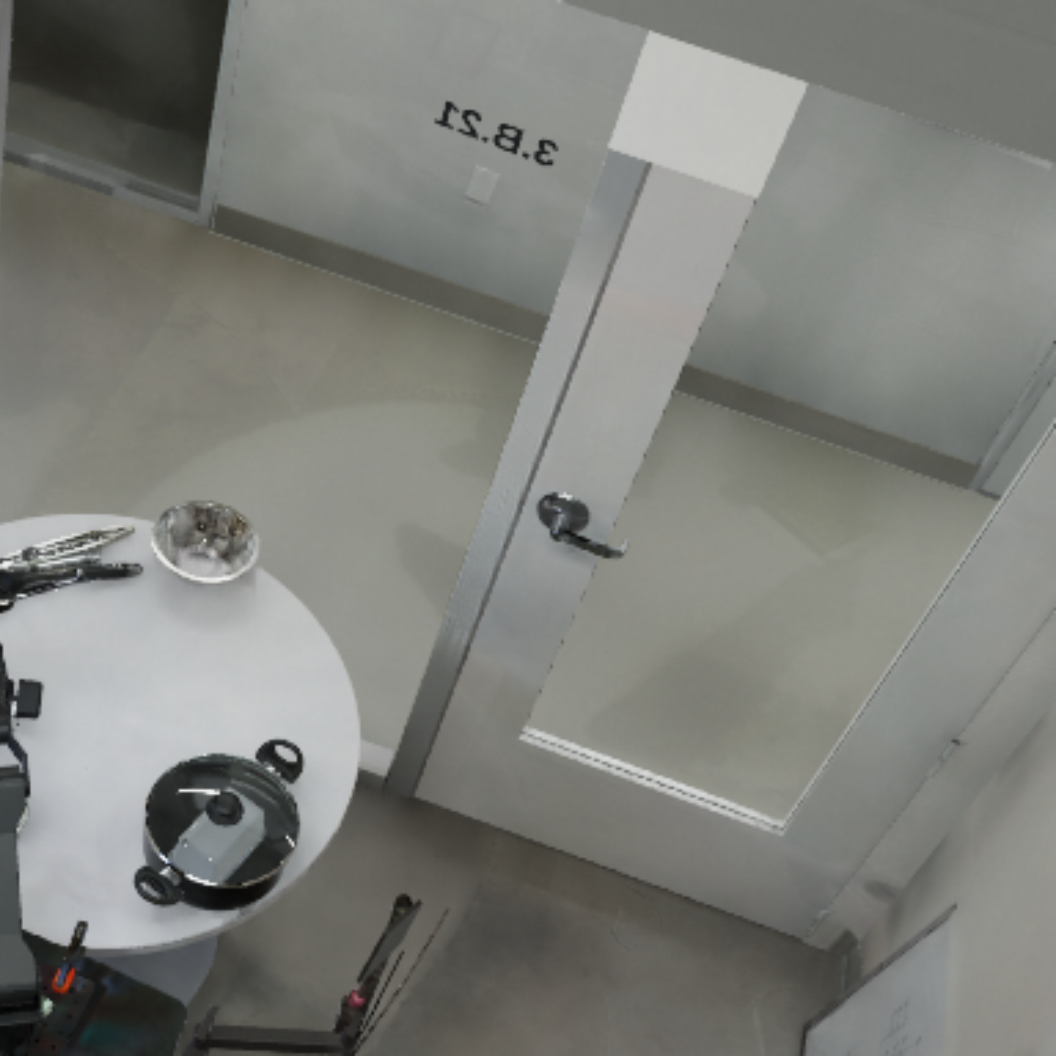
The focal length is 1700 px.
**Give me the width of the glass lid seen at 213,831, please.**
0.24 m

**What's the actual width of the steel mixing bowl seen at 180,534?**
0.19 m

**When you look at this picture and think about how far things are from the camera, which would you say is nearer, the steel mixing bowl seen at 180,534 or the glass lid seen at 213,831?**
The glass lid

